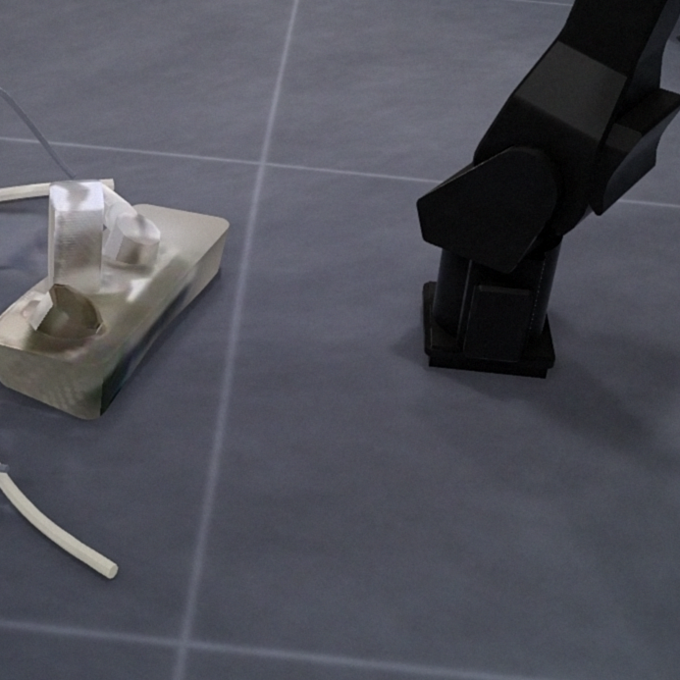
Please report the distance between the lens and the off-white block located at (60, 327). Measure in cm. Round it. 52
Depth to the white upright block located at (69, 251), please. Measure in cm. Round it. 54
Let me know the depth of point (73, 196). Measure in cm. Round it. 54
